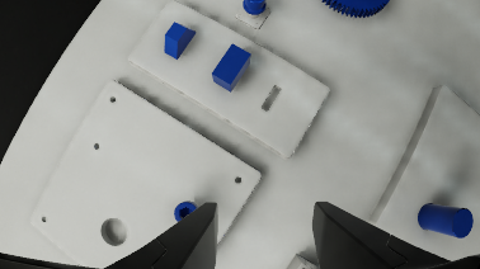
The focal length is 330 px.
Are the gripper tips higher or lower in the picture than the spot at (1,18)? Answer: lower
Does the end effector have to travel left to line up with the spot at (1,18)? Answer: yes
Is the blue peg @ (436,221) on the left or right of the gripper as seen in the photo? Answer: right
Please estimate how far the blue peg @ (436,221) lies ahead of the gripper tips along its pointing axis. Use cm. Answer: 3.9 cm
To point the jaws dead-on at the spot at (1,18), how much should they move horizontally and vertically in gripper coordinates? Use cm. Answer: left 20.9 cm / up 9.5 cm
